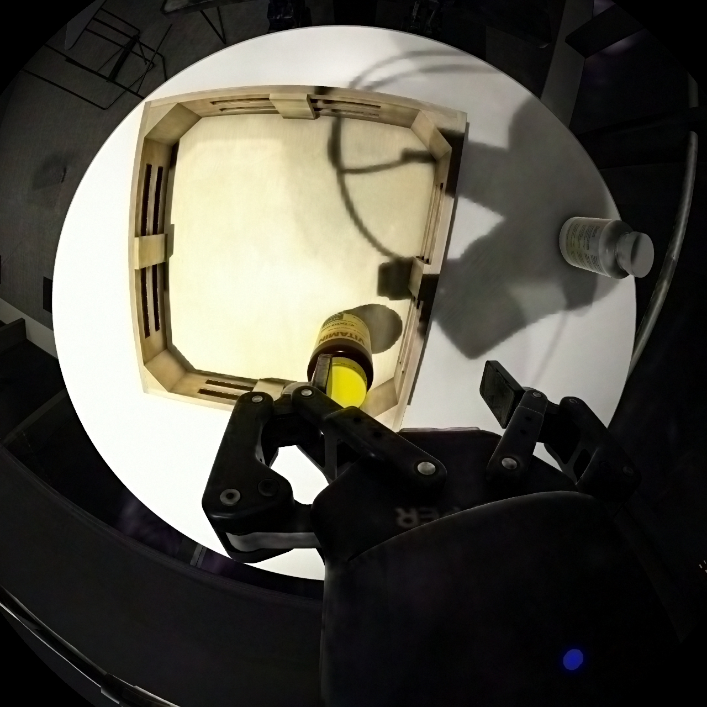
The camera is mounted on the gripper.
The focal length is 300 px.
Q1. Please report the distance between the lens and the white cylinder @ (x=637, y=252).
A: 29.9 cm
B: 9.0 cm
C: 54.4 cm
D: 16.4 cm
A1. D

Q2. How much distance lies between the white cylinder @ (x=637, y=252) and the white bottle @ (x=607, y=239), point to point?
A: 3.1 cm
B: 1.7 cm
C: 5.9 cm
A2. A

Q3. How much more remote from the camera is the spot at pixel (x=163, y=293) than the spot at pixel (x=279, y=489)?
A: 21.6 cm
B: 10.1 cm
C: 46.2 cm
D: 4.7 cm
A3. A

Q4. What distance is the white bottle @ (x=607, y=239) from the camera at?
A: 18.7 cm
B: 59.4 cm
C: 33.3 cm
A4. A

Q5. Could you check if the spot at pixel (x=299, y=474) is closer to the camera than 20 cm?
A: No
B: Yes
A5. A

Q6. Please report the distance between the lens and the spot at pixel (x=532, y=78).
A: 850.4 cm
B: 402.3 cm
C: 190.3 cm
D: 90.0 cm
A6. D

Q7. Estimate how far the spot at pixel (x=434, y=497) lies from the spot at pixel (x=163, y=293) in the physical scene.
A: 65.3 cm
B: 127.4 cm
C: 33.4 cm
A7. C

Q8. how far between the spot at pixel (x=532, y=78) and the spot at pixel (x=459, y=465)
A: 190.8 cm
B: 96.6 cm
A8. A

